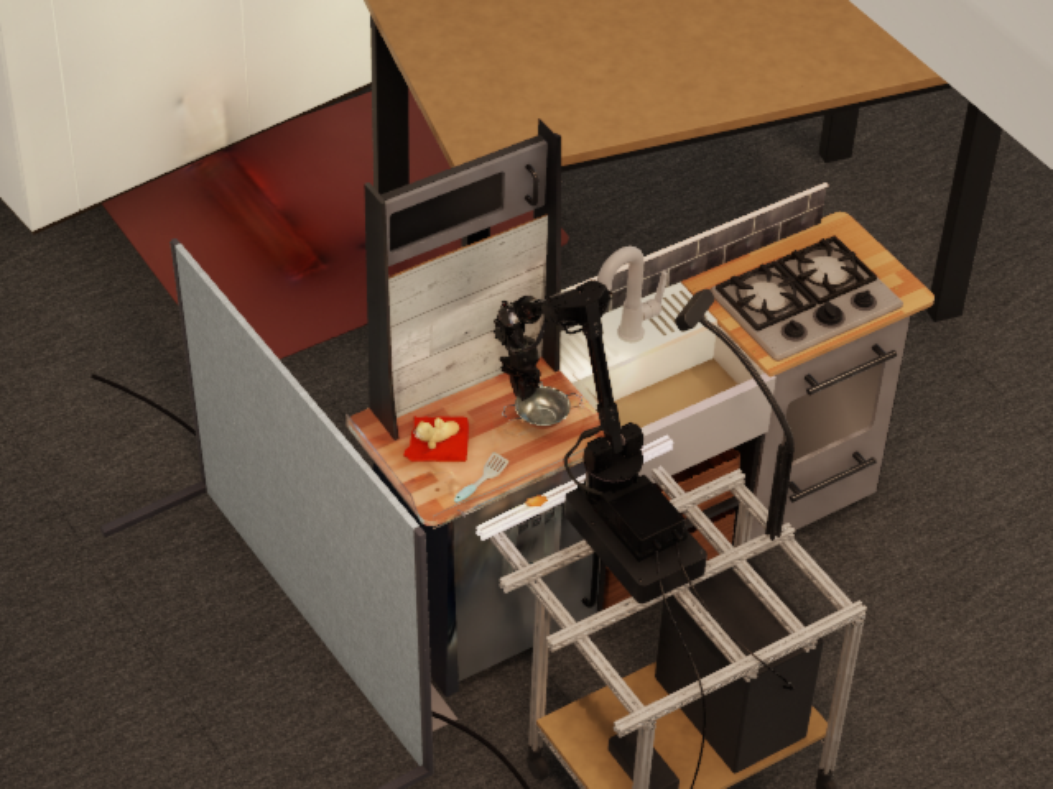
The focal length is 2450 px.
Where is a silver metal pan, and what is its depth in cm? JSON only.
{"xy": [533, 411], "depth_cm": 424.0}
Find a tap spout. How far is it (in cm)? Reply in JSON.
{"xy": [637, 255], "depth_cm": 426.7}
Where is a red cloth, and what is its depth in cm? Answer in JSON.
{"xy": [422, 454], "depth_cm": 418.5}
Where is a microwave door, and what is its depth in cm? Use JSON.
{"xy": [446, 212], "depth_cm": 401.4}
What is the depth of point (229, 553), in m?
4.717
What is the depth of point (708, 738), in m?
4.213
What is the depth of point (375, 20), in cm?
475.8
